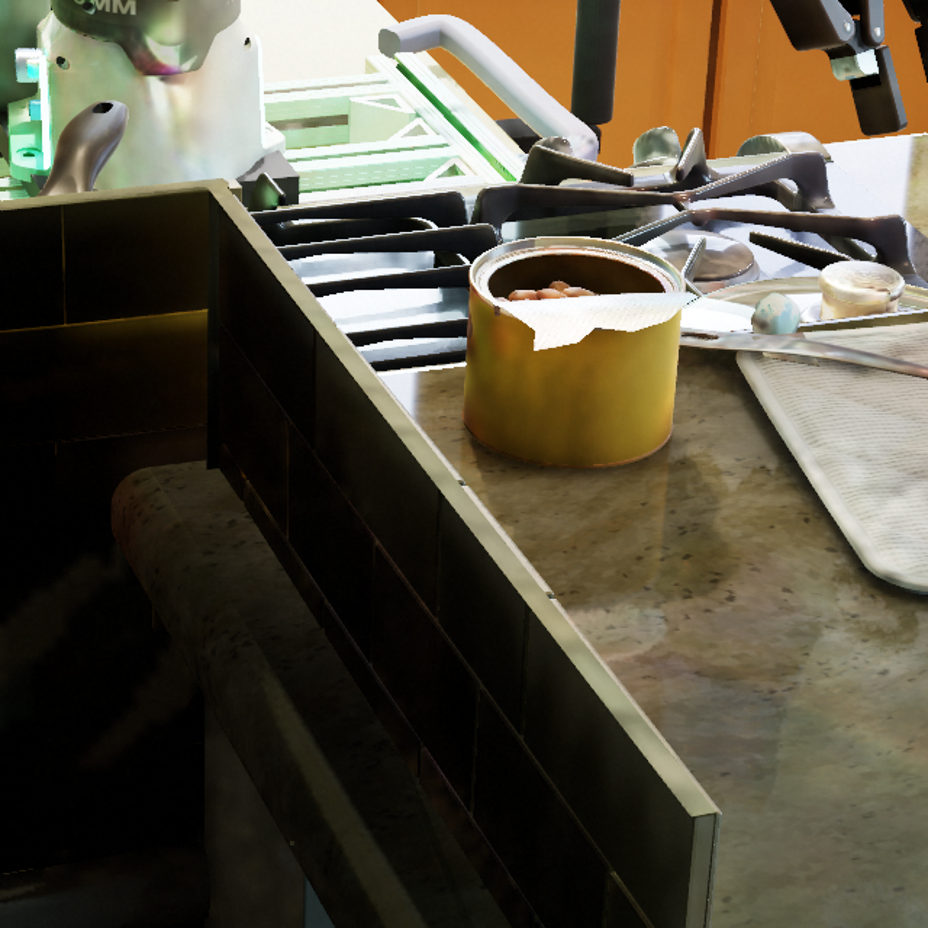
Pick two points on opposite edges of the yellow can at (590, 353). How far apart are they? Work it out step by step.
Real span ≈ 8.2 cm
Edges: (467, 347), (678, 358)
Span in pixels = sqrt((678 - 467)^2 + (358 - 347)^2) = 211 px
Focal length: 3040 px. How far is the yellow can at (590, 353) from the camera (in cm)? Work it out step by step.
Distance from the camera = focal length * real span / span in pixels = 3040 * 8.2 / 211 = 118.1 cm
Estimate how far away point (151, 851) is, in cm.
123.9
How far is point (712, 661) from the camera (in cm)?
104.9
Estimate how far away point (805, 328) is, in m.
1.304
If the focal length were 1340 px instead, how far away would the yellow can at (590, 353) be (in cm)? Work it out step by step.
Distance from the camera = focal length * real span / span in pixels = 1340 * 8.2 / 211 = 52.1 cm
